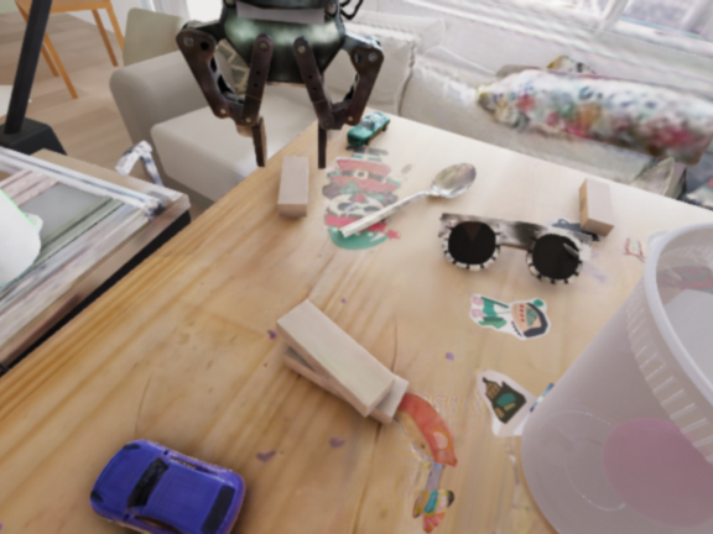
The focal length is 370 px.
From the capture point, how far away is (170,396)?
0.219 m

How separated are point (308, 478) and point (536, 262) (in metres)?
0.228

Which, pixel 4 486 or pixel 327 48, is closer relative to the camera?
pixel 4 486

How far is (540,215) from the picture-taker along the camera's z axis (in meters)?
0.361

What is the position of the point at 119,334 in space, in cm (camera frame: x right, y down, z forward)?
(-15.3, 4.3, 24.3)

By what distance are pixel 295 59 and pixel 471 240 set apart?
0.627 feet

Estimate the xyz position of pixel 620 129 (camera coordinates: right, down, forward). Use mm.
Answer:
(827, -431, 1115)

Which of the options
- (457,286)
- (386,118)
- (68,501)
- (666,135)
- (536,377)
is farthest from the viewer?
(666,135)

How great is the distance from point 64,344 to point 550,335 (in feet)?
1.071

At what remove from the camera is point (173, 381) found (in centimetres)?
22.5

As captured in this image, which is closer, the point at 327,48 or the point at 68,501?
the point at 68,501

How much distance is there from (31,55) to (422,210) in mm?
809

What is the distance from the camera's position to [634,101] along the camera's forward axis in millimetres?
1106

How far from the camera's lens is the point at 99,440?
201 mm

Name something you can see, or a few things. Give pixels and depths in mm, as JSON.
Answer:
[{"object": "wooden block", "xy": [290, 197], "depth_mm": 326}, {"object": "flowered pillow", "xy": [636, 101], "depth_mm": 1104}, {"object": "blue toy car", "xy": [212, 504], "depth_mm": 167}, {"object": "white sunglasses", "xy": [475, 254], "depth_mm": 301}]

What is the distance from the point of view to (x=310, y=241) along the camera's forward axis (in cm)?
31.3

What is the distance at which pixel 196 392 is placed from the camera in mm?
222

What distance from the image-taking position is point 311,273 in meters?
0.289
